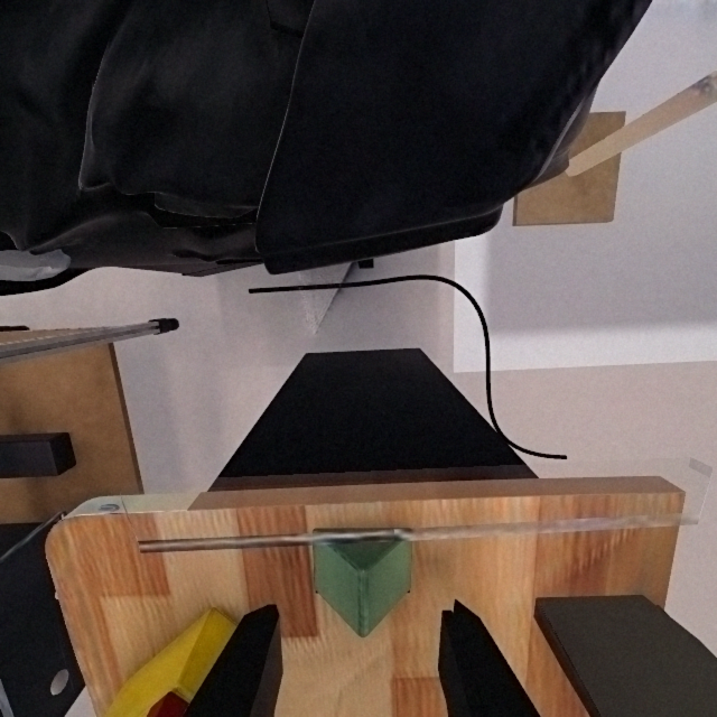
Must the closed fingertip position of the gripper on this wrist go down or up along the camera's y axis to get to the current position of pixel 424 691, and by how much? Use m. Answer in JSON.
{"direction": "down", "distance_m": 0.064}

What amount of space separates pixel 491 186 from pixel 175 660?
0.198 meters

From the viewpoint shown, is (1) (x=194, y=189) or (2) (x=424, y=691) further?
(2) (x=424, y=691)

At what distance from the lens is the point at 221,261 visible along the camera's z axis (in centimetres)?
29.6

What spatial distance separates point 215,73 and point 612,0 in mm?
109

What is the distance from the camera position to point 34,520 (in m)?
0.546

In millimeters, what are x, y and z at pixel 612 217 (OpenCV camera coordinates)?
(469, -260, 592)

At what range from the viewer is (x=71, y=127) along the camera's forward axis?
0.338 feet

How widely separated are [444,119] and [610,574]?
17.9 centimetres

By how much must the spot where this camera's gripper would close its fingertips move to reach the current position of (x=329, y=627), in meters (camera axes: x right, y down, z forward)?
(-0.013, 0.029, 0.035)

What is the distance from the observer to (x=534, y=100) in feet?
0.270

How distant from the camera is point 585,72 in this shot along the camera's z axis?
83mm

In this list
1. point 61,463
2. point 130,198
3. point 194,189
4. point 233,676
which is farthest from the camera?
point 61,463

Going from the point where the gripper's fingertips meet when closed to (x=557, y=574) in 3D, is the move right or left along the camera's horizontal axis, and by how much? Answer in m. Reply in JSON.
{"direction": "right", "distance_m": 0.082}

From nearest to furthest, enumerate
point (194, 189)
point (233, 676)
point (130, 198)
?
1. point (233, 676)
2. point (194, 189)
3. point (130, 198)

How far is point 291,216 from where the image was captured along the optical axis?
8.9 centimetres

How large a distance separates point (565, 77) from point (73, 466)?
0.714m

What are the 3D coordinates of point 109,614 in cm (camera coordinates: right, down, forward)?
(-10.6, 10.9, 13.7)

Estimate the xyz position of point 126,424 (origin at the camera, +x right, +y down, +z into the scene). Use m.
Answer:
(-0.372, 0.105, 0.514)

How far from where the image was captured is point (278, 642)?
95 millimetres

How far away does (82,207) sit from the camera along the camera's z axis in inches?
4.42

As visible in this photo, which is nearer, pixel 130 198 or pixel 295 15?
pixel 295 15

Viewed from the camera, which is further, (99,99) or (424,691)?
(424,691)

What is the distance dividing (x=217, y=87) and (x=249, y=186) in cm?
2.8

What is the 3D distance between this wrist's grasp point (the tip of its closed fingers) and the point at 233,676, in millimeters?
41

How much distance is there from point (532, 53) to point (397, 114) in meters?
0.037

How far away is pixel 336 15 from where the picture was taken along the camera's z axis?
74 millimetres
